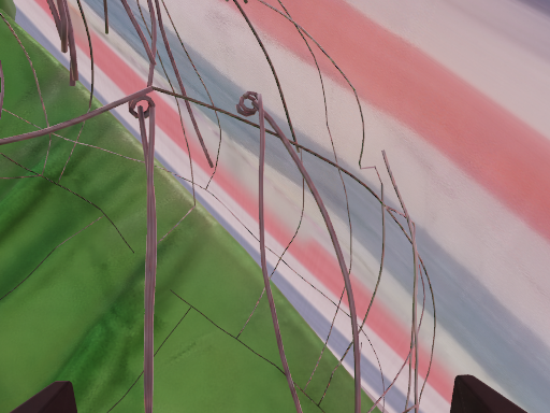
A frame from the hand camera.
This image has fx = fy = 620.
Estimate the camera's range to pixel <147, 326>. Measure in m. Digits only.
0.134
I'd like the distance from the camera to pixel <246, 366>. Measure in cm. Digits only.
39.6
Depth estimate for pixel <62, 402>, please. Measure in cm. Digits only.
10.4
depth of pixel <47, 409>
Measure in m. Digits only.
0.097
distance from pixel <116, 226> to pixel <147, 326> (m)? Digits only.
0.327
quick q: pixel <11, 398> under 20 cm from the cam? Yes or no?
No.
